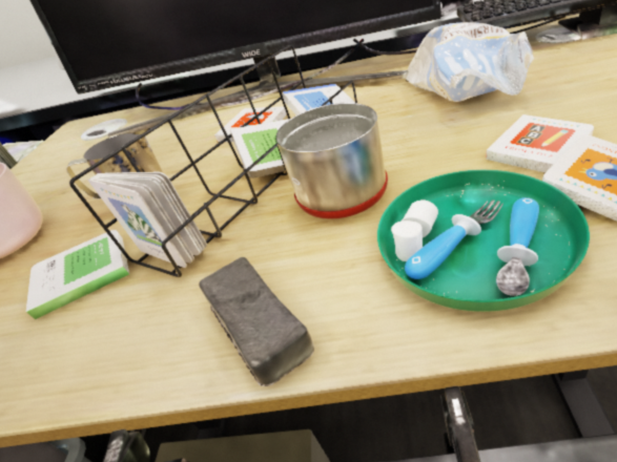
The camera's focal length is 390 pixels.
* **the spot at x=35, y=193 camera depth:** 717 mm
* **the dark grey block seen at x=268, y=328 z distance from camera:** 310 mm
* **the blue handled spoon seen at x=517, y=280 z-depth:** 302 mm
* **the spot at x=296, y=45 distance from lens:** 771 mm
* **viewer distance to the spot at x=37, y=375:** 385 mm
